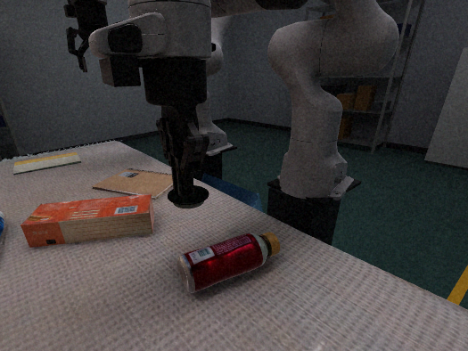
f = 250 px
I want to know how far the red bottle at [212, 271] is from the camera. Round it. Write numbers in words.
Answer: thirty-six centimetres
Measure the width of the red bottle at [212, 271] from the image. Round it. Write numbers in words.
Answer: five centimetres
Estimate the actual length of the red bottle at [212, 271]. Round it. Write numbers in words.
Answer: fifteen centimetres
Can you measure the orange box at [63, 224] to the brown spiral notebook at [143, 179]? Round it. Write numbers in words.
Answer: thirty-one centimetres
